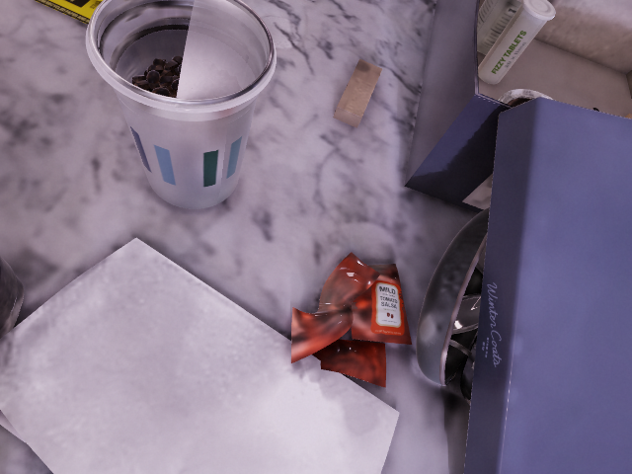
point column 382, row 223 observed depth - 350 millimetres
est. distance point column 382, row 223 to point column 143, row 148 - 193 millimetres
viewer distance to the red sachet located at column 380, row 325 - 297 millimetres
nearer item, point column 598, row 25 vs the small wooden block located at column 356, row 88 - The small wooden block located at column 356, row 88
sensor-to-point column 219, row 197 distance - 310 millimetres
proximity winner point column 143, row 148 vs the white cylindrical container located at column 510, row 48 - Point column 143, row 148
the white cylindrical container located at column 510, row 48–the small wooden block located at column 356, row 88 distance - 170 millimetres
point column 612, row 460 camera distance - 243 millimetres
